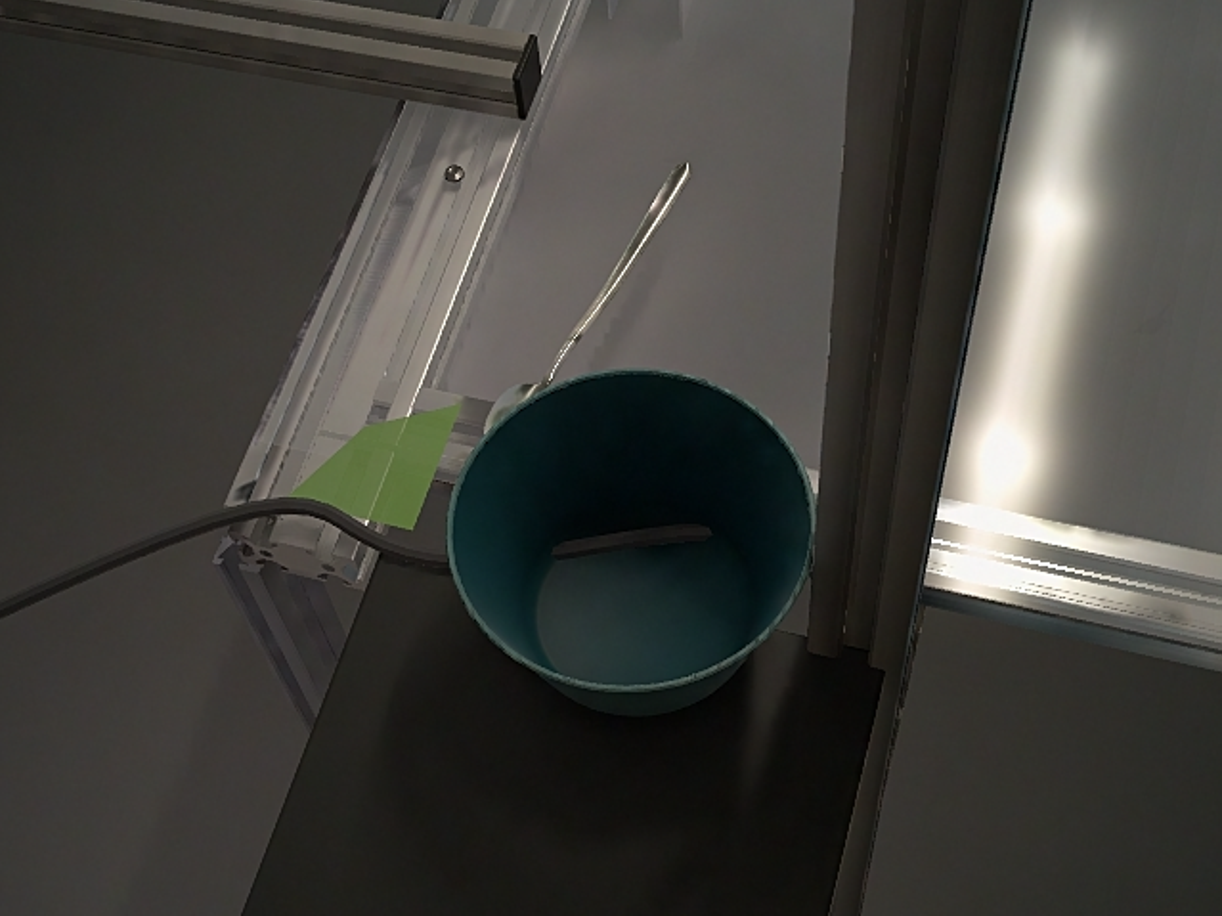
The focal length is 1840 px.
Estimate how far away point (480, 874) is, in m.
0.717
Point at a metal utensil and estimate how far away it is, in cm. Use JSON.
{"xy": [630, 255], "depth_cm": 85.0}
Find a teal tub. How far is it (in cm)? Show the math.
Location: (681, 597)
Endpoints: (513, 657), (749, 402)
Span in the image = √((749 - 513)² + (657 - 402)²) = 347 px
True span ≈ 13.6 cm
Depth = focal length × true span / span in the image = 1840 × 13.6 / 347 = 72.1 cm
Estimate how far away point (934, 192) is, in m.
0.502
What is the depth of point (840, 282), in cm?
53.0
